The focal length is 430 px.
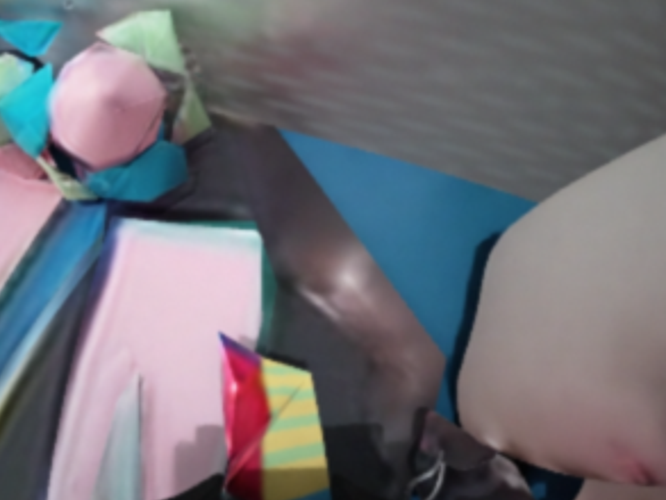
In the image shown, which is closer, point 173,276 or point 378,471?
point 378,471

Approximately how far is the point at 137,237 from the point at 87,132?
0.072m

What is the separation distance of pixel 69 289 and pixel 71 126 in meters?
0.097

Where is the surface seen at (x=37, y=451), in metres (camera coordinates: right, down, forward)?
(-0.150, 0.112, 0.170)

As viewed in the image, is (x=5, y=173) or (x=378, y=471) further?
(x=5, y=173)

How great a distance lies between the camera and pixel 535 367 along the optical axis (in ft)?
0.459

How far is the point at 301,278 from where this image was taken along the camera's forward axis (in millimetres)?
231

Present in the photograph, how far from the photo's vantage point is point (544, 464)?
13.6 cm

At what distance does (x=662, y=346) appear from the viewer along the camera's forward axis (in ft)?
0.311

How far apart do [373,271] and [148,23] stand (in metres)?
0.186

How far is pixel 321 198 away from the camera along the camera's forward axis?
0.835 ft

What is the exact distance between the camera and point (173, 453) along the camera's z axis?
181 millimetres

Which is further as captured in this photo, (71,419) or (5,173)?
(5,173)

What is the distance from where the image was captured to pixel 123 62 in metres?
0.172

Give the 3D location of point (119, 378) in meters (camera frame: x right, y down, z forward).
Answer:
(-0.106, 0.068, 0.192)

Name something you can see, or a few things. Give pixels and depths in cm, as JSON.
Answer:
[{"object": "scissors", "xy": [117, 467], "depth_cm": 16.6}, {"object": "candy wrapper", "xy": [289, 467], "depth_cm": 12.5}]

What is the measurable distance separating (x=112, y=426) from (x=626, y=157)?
24.6cm

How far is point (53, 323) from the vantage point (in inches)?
7.91
